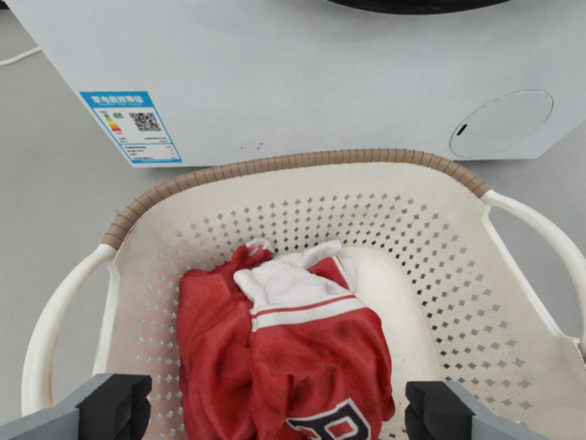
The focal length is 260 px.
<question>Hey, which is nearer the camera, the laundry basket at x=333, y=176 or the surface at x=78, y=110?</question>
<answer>the laundry basket at x=333, y=176</answer>
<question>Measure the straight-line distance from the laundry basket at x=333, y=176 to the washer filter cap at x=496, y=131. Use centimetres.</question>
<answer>26.3 centimetres</answer>
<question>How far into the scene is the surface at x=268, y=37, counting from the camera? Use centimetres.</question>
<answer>23.0 centimetres</answer>
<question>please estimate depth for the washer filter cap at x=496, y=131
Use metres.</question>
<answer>0.343 metres</answer>
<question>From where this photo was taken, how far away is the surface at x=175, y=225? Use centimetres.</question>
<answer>22.4 centimetres</answer>
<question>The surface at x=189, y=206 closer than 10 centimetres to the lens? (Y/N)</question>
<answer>N</answer>
